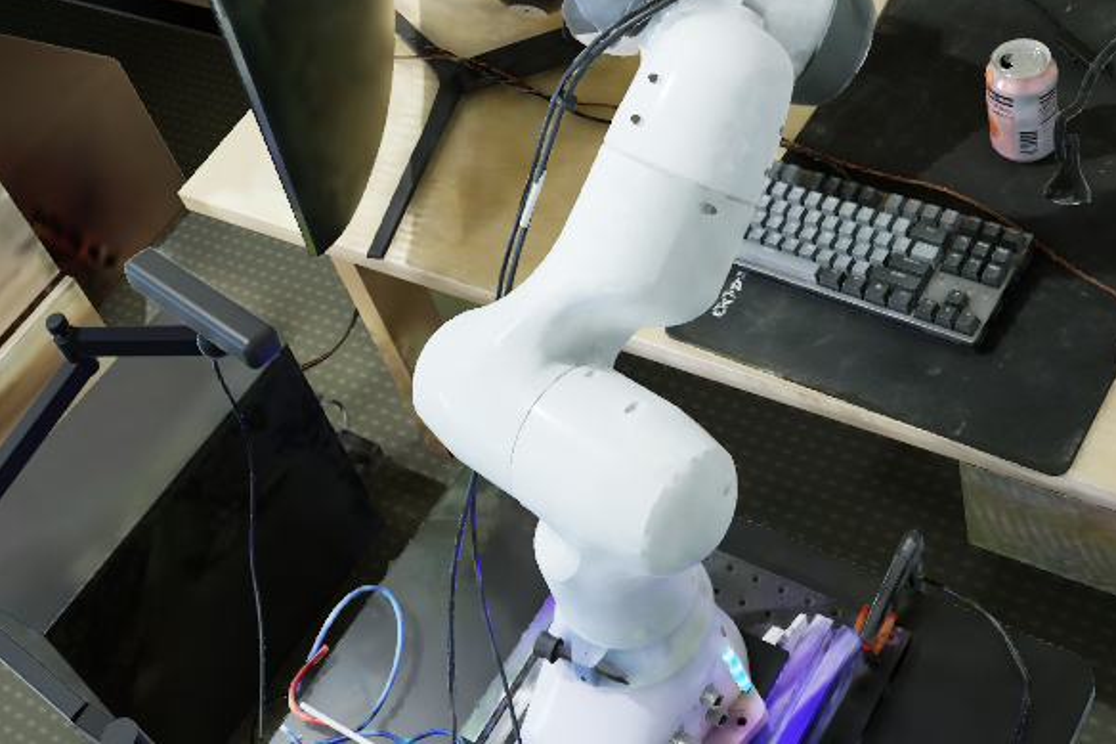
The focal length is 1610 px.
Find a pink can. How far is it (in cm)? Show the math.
Position in the image: (1025, 65)
Edge pixels: (1022, 38), (1022, 162)
Size in pixels = 162 - 38 = 124 px
True size ≈ 12.4 cm
Depth = focal length · true size / size in pixels = 1610 · 12.4 / 124 = 161.0 cm
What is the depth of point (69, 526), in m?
2.033
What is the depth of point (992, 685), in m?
1.293
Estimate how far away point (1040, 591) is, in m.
2.106
